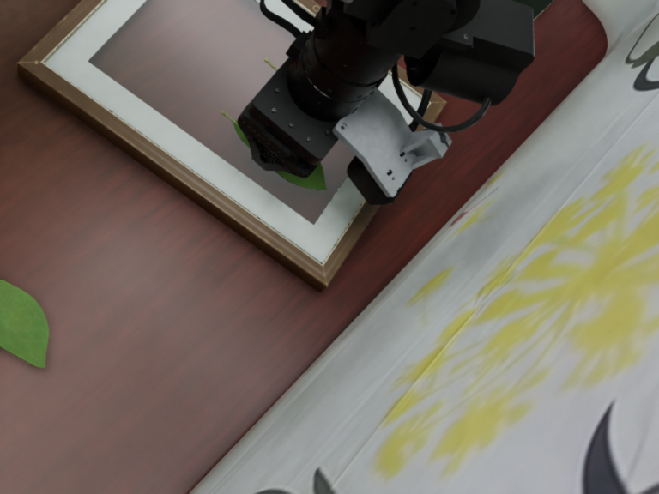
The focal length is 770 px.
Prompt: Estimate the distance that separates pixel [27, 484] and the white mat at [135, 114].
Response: They're about 30.3 centimetres apart.

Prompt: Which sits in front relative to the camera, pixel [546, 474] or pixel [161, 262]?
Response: The nearer one is pixel [546, 474].

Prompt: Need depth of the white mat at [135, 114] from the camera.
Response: I'd estimate 64.3 centimetres.

